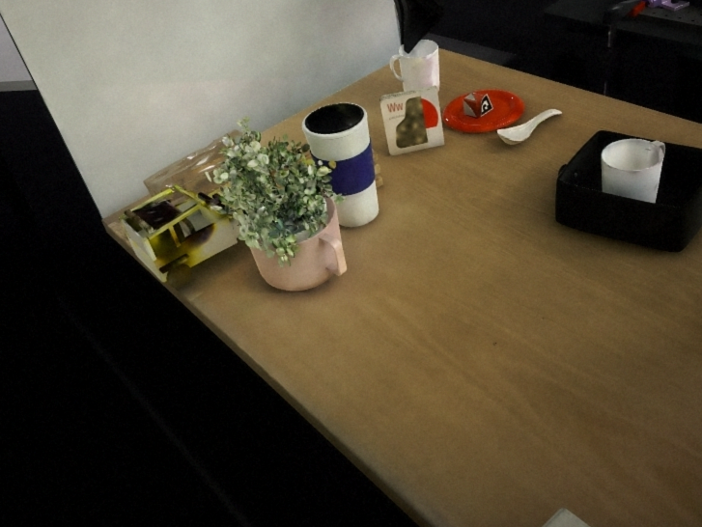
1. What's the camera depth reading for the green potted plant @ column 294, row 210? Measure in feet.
~3.2 ft
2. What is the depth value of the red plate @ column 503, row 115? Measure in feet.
~4.1 ft
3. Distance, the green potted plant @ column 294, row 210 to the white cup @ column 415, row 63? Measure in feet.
~1.5 ft
